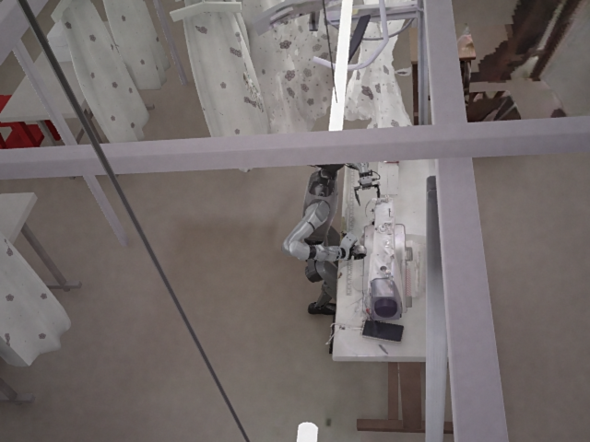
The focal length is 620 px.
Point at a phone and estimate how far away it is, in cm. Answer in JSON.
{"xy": [394, 335], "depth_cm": 239.5}
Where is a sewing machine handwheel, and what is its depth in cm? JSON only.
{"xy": [382, 309], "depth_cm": 228.1}
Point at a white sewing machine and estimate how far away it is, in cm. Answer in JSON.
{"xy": [380, 256], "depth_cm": 240.7}
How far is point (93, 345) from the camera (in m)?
3.581
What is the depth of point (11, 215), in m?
3.257
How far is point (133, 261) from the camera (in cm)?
398.6
